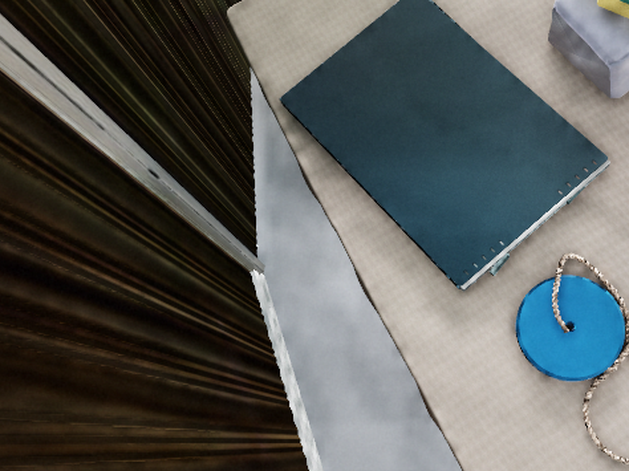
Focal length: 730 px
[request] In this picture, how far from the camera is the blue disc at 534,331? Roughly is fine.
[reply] Maybe 72 cm.
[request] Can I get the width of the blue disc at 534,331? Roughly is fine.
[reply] It measures about 10 cm.
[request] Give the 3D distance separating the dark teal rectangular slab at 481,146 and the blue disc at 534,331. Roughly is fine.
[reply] Estimated: 20 cm.
